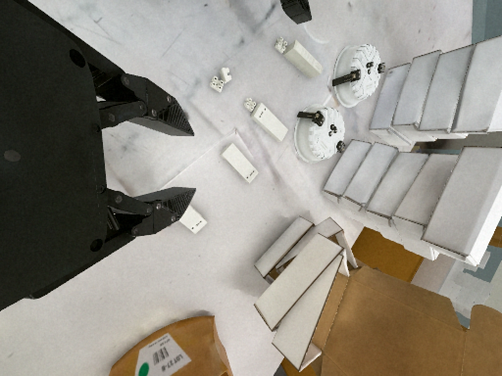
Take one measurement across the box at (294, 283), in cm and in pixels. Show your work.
Real size ~ 20.9 cm
Edges: (261, 317), (336, 242)
Apparent size = sqrt((336 - 261)**2 + (317 - 242)**2) = 106 px
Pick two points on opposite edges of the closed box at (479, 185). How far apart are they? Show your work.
Real size ~ 21.5 cm
Edges: (447, 255), (497, 147)
Apparent size = sqrt((497 - 447)**2 + (255 - 147)**2) = 119 px
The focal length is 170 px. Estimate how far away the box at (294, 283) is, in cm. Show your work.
Depth = focal length * real size / apparent size = 170 * 20.9 / 106 = 33.5 cm
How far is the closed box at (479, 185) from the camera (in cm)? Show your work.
Depth = focal length * real size / apparent size = 170 * 21.5 / 119 = 30.7 cm
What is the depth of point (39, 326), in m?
0.28
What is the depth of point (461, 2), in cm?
71.2
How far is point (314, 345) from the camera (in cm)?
41.0
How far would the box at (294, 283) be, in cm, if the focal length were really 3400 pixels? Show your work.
Depth = focal length * real size / apparent size = 3400 * 20.9 / 106 = 670.4 cm
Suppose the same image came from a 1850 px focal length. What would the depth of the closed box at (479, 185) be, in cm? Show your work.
Depth = focal length * real size / apparent size = 1850 * 21.5 / 119 = 334.2 cm
